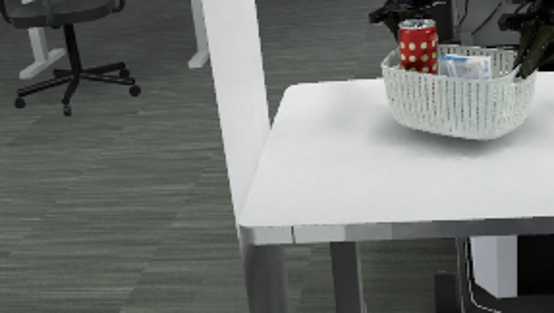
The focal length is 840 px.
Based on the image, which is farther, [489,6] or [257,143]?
[489,6]

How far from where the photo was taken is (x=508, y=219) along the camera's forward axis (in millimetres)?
1022

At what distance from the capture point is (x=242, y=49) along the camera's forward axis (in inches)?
47.02

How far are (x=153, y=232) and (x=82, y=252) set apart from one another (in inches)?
9.34

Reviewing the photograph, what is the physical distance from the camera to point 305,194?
114.8 centimetres

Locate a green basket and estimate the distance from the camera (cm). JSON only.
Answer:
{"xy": [495, 124], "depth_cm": 118.3}

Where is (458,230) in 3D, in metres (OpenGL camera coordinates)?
(0.224, -0.092, -1.037)

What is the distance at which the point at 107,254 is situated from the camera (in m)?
2.678

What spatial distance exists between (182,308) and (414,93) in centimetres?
126.8

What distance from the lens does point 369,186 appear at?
114.9 cm

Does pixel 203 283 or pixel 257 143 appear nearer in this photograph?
pixel 257 143

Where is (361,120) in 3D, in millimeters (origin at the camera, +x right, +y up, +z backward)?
(140, 59, -1392)

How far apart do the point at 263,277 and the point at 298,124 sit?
0.290m

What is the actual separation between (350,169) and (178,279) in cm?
137.1

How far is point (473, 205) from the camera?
1.061 m

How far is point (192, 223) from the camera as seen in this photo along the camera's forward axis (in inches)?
110.97

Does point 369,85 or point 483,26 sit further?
point 483,26

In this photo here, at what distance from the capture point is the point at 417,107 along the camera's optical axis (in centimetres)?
123.8
